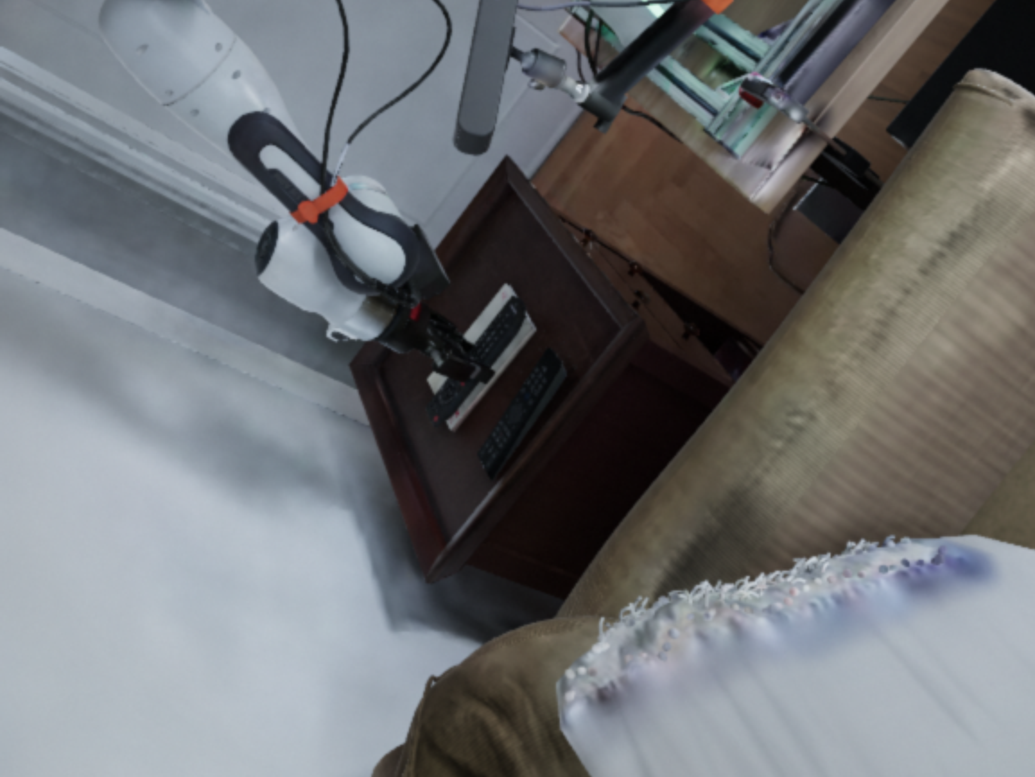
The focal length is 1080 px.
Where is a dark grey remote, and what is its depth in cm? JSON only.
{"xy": [544, 374], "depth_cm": 135.2}
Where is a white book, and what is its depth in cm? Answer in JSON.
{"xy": [460, 417], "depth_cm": 148.1}
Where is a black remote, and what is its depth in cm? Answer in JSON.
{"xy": [490, 338], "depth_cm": 146.5}
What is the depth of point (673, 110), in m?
1.346
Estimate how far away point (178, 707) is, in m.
1.050
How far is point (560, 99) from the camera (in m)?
2.861
